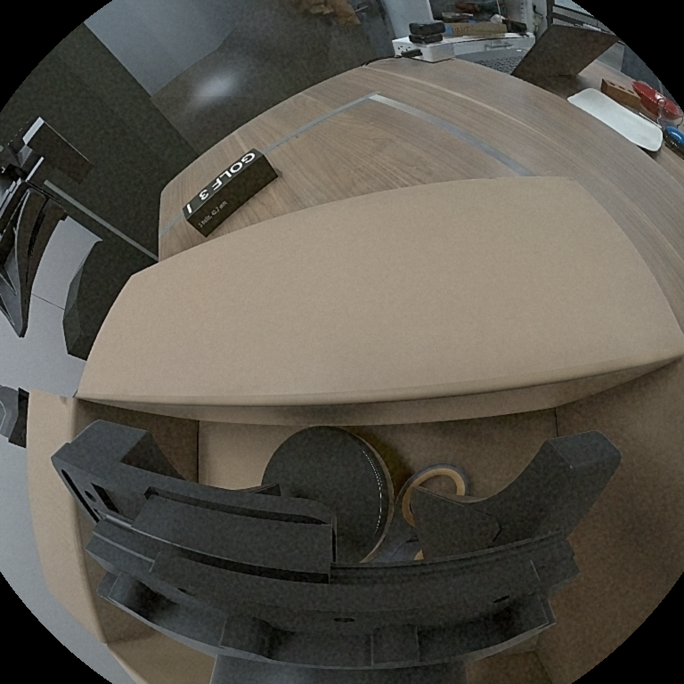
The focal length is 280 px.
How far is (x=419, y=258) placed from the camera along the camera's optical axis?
3.58 inches

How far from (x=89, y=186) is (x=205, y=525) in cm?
200.1

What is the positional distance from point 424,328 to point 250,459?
0.196 meters

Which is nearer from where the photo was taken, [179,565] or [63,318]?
[179,565]

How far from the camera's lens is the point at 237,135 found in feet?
1.537

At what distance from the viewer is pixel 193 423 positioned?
23.7 cm

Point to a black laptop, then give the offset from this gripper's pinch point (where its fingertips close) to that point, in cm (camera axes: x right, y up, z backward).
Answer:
(497, 62), offset (38.7, 78.4, -23.9)

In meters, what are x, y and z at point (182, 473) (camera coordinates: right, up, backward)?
(-0.144, -0.118, -0.209)

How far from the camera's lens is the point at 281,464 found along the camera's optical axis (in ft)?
0.534

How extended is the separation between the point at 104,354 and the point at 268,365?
0.130 m

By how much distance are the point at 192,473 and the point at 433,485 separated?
0.209 m

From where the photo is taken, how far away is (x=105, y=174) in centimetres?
102.9

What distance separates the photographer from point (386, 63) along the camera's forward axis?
422mm

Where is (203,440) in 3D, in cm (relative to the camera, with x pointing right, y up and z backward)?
(-13.1, -9.3, -23.5)

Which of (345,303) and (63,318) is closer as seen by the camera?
(345,303)

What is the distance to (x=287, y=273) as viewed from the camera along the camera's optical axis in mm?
108

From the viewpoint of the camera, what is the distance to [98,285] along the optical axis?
101.7cm

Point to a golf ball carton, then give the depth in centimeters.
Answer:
[223, 192], 31.6 centimeters

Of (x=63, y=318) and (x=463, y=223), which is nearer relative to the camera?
(x=463, y=223)
